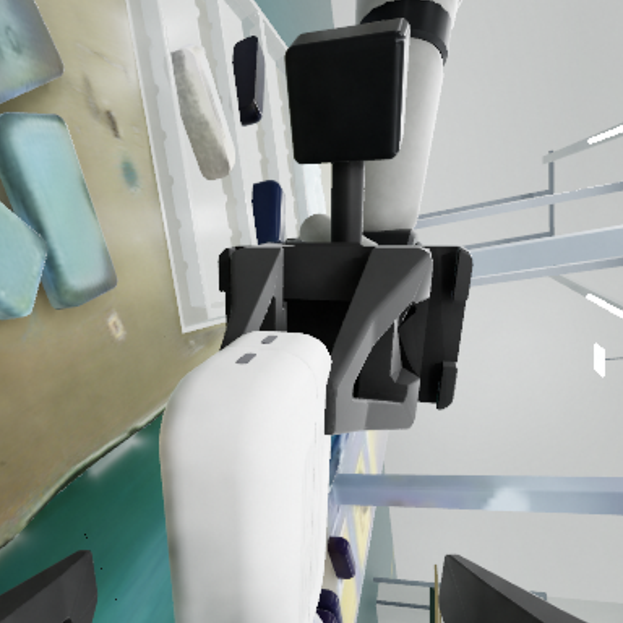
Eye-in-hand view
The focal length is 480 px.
0.2 metres: is the white rounded block seen at <210, 148> farther than that from the camera? Yes or no?
Yes.
Please determine how far apart the white rounded block seen at <210, 148> and the surface at <395, 33> are. Use m.
I'd say 0.239 metres.
How far does the surface at <395, 33> lie from the point of view of this shot (m)?
0.181 metres from the camera.
Is the surface at <312, 511> more remote from the camera than the surface at <262, 591>? Yes or no?
Yes.
